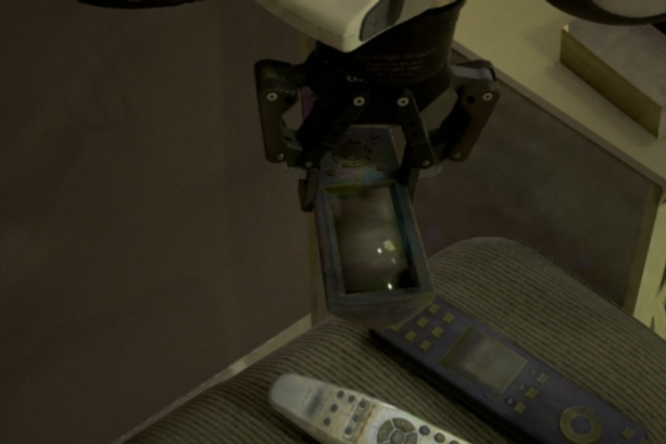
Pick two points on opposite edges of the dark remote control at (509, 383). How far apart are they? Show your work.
Real span ≈ 5.4 cm
Opposite edges: (488, 417), (529, 353)
Apparent span = √((529 - 488)² + (417 - 353)²) = 76 px
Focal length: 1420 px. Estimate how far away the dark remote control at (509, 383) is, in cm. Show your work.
Depth = focal length × real span / apparent span = 1420 × 5.4 / 76 = 100.9 cm
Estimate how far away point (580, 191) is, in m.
1.084
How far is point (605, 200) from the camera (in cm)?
106.6
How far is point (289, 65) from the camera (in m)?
0.808
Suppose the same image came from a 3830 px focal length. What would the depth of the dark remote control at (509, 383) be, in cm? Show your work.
Depth = focal length × real span / apparent span = 3830 × 5.4 / 76 = 272.1 cm
